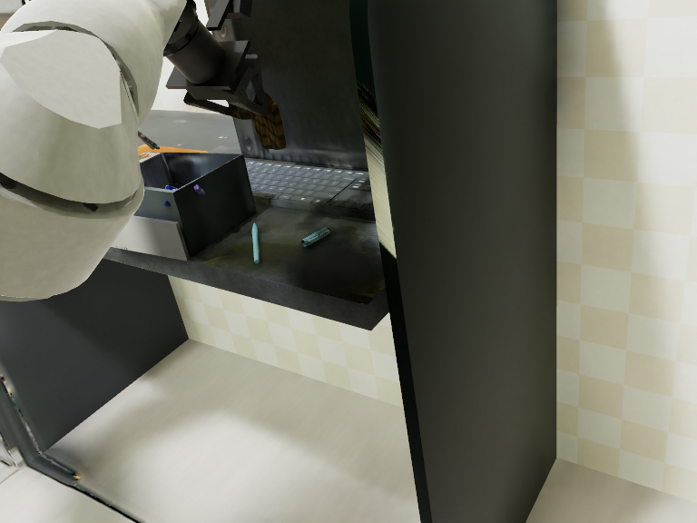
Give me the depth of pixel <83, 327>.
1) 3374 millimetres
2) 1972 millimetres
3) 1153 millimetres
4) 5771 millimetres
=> 2
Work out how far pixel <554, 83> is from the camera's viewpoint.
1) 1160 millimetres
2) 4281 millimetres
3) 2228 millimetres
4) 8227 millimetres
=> 1
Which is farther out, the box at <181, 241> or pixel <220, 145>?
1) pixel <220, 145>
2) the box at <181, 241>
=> 1
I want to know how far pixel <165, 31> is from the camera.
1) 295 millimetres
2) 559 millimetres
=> 2
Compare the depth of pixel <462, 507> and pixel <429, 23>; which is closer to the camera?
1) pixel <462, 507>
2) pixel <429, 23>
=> 2
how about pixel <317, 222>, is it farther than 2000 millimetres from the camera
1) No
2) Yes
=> 1
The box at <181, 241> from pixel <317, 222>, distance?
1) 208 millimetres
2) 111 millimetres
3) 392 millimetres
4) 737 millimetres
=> 1
